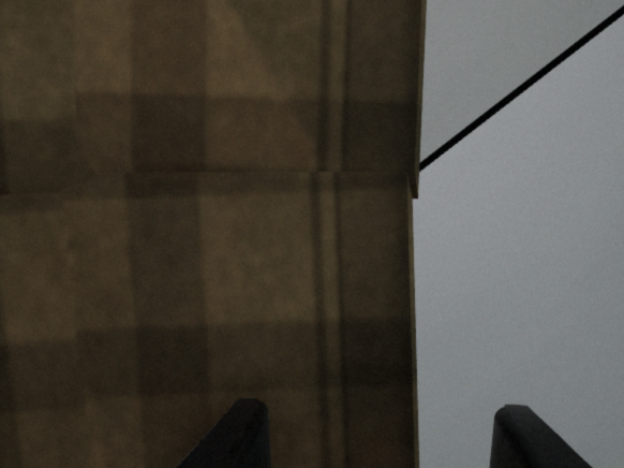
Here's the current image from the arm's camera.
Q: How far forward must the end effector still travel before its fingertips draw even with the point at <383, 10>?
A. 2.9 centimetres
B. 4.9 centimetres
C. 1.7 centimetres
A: A
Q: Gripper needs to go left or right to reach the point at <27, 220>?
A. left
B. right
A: A
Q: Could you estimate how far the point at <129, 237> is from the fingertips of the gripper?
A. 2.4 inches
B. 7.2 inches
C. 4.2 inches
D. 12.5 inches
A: A
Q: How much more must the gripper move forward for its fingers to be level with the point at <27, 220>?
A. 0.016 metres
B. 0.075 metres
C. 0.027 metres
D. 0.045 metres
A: A
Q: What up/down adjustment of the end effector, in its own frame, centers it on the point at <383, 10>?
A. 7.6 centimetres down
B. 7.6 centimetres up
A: B
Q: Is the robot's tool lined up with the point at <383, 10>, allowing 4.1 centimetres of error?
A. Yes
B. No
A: B
